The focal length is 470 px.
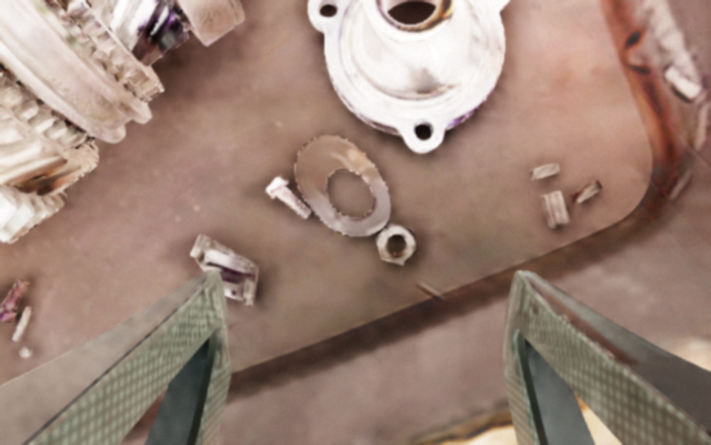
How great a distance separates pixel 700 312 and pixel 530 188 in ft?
0.31

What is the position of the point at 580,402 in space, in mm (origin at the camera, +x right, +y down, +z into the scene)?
(56, 45, 118)

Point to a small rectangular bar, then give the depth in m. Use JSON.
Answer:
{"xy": [553, 170], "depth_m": 0.214}

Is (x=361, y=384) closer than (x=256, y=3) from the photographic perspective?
Yes

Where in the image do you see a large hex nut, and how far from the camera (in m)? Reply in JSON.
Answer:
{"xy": [410, 234], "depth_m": 0.211}

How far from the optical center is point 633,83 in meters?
0.22

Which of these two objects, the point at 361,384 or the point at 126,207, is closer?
the point at 361,384

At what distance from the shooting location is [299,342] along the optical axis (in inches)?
8.59

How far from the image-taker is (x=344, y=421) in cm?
15.0

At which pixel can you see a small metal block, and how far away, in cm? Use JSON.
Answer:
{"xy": [234, 265], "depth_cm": 20.6}

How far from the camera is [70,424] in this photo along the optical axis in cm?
4.8

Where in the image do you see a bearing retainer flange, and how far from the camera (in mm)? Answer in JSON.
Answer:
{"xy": [380, 82], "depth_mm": 202}

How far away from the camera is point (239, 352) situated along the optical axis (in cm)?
21.8

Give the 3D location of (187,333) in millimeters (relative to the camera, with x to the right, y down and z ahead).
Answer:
(-27, 18, 77)

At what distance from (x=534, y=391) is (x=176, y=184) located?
0.598 feet

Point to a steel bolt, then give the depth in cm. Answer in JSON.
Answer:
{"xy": [297, 205], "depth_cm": 21.2}

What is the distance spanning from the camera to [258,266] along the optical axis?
0.21m

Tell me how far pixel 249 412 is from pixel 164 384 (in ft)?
0.43

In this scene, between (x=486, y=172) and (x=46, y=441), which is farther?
(x=486, y=172)

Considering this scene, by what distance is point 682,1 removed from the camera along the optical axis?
0.19 meters

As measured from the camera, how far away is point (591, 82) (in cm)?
22.0

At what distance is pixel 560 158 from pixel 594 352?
0.17 m

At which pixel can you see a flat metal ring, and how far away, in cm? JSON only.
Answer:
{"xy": [331, 154], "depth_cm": 21.6}
